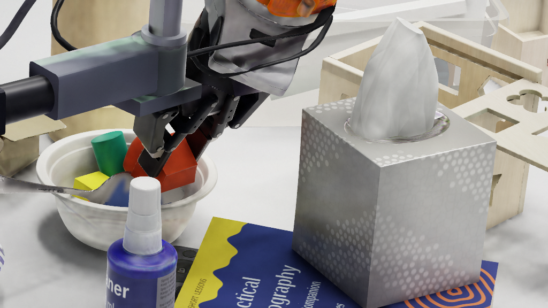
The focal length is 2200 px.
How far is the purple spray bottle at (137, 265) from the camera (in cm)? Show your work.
Physical span ≈ 5.0 cm
Opposite edges: (107, 264), (176, 267)
Span in pixels = √((176 − 107)² + (267 − 264)²) = 69 px
Depth = focal length × physical span / span in pixels = 2200 × 5.0 / 69 = 159.4 cm
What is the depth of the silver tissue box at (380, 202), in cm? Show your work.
Physical span ≈ 15.6 cm
Opposite edges: (296, 196), (488, 211)
Span in pixels = √((488 − 296)² + (211 − 196)²) = 193 px
Depth = focal length × physical span / span in pixels = 2200 × 15.6 / 193 = 177.8 cm
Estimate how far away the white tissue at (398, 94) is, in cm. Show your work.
Physical span ≈ 9.0 cm
Opposite edges: (386, 137), (419, 29)
Span in pixels = √((419 − 386)² + (137 − 29)²) = 113 px
Depth = focal length × physical span / span in pixels = 2200 × 9.0 / 113 = 175.2 cm
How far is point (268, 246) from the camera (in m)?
1.823
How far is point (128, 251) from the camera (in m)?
1.596
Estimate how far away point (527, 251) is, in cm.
194.3
